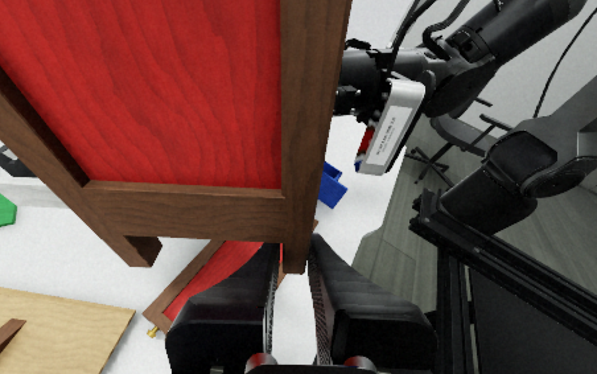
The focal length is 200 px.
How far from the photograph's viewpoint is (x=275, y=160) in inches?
2.77

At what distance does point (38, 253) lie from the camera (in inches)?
7.35

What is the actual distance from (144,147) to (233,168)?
30mm

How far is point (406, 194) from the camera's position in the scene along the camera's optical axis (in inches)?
73.92

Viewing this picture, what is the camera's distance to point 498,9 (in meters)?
0.200

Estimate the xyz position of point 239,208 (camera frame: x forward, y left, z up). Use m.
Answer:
(0.080, 0.025, -0.009)

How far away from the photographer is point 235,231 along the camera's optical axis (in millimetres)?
91

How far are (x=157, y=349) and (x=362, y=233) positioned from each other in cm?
31.4

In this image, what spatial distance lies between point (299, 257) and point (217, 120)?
0.255ft

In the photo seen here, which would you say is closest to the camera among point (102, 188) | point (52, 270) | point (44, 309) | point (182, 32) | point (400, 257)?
point (182, 32)

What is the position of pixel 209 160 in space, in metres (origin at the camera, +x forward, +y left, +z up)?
(0.069, 0.032, 0.009)

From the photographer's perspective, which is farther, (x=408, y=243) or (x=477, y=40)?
(x=408, y=243)

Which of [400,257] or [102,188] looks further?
[400,257]

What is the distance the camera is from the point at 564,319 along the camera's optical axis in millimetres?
388

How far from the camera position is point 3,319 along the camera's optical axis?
142mm

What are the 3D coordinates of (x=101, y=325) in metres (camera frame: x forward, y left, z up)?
(0.160, 0.177, -0.124)

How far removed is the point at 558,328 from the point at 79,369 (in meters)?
0.663

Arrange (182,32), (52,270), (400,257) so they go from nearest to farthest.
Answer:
(182,32)
(52,270)
(400,257)

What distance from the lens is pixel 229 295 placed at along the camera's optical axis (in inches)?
2.14

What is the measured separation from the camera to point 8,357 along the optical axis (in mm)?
130

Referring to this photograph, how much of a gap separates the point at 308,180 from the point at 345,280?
0.036 m

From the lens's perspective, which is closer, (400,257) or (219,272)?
(219,272)

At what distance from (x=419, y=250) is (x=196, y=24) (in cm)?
171.8
